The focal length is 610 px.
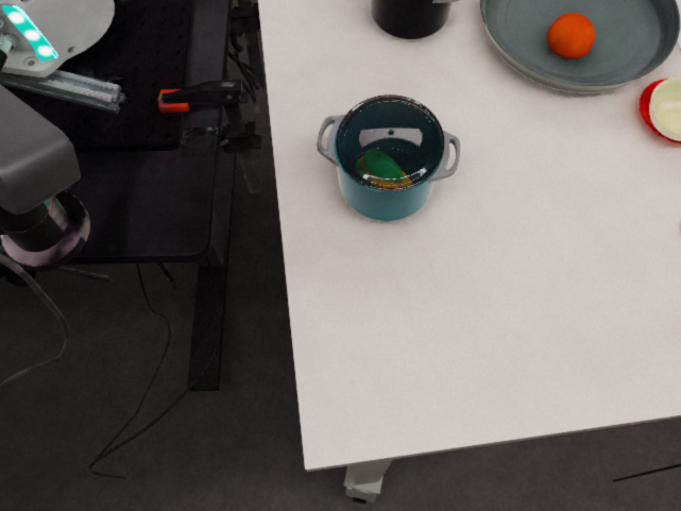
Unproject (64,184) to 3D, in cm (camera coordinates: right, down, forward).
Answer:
(-11.8, -3.1, 26.3)

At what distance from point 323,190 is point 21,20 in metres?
0.371

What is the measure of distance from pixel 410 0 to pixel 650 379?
1.627ft

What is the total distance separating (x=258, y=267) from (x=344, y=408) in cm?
91.7

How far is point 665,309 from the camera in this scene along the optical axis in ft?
2.087

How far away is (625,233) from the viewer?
0.671 meters

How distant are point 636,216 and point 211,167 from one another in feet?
1.612

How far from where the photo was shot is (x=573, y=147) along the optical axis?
71.6cm

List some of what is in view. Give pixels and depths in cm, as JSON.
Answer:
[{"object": "teal pot", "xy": [395, 201], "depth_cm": 62.6}, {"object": "black pot", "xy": [414, 14], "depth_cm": 73.5}]

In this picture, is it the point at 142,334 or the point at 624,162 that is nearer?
the point at 624,162

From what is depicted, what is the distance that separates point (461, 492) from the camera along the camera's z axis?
1.284 m

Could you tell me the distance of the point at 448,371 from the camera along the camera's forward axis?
0.617 meters

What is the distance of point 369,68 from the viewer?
76.8cm

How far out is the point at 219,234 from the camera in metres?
1.368

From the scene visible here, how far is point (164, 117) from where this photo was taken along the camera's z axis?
2.417 ft

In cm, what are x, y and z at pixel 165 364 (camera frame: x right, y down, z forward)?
(-39.6, 24.7, 140.7)

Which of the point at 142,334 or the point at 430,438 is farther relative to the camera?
the point at 142,334

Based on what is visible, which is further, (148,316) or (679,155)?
(148,316)
